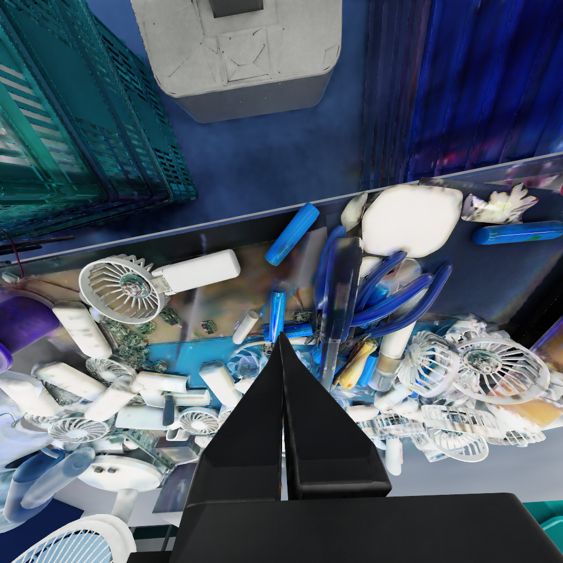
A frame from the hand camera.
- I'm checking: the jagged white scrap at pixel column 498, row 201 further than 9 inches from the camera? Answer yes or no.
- No
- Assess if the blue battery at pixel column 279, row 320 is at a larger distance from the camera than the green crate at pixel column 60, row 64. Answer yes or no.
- No
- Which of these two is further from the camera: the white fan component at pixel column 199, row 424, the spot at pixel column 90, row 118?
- The spot at pixel column 90, row 118
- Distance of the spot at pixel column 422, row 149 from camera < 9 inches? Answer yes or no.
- No
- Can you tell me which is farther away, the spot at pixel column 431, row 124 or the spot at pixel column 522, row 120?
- The spot at pixel column 431, row 124
